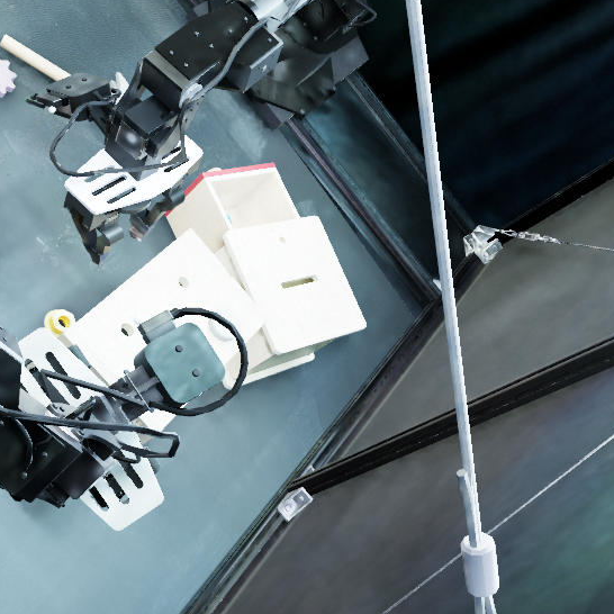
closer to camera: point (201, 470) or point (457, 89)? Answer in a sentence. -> The nearer one is point (201, 470).
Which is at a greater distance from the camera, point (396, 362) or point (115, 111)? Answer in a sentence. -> Point (396, 362) sits farther back.
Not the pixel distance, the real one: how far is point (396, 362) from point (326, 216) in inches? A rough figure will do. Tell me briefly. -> approx 9 inches
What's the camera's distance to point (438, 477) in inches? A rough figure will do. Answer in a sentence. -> The depth is 36 inches.
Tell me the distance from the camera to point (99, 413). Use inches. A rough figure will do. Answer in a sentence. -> It's 26 inches away.
